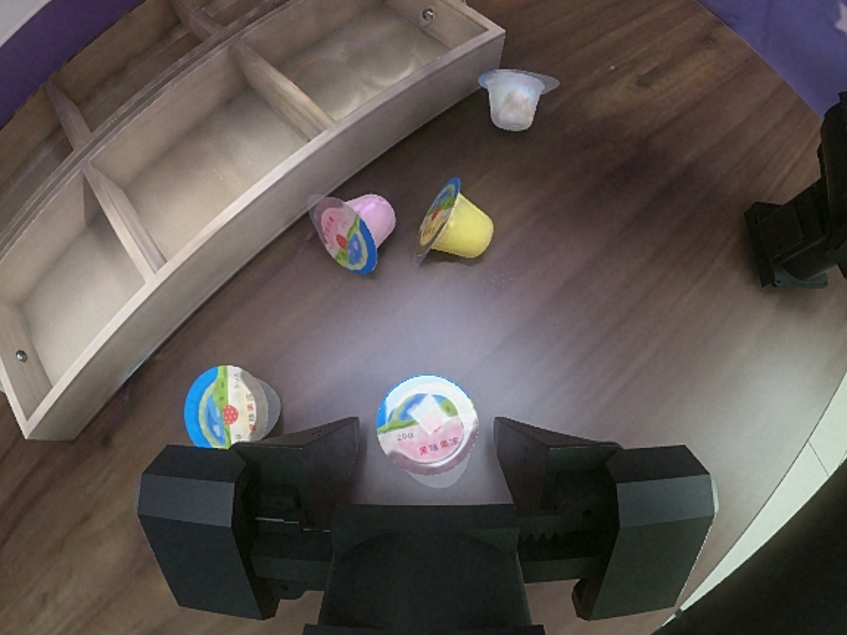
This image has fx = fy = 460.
need width of the pink jelly cup at column 420, row 430
A: 104 mm B: 49 mm
B: 49 mm
How far is the small yellow jelly cup at column 470, row 230 from where the picture was taken?
A: 244 mm B: 707 mm C: 415 mm
A: 244 mm
What's the as-the-crow-flies distance from the small yellow jelly cup at column 470, row 230 to the white jelly cup at column 508, row 87?
A: 152 mm B: 106 mm
B: 106 mm
